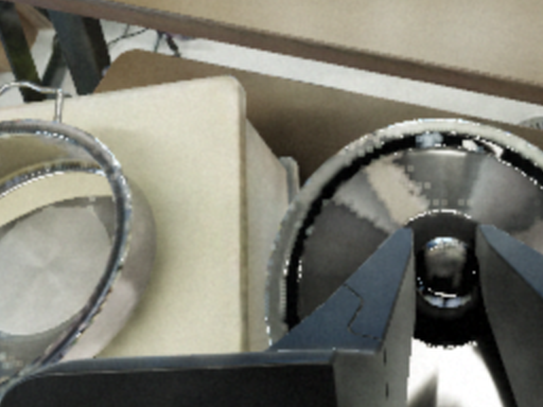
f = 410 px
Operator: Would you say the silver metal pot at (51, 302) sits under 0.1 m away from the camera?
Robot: No
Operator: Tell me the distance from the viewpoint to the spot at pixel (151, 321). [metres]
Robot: 0.182
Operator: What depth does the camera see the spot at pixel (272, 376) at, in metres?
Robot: 0.037
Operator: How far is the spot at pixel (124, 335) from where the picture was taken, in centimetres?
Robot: 18.4
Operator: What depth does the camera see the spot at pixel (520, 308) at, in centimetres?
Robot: 6.6
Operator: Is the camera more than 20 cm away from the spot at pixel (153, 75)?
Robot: Yes
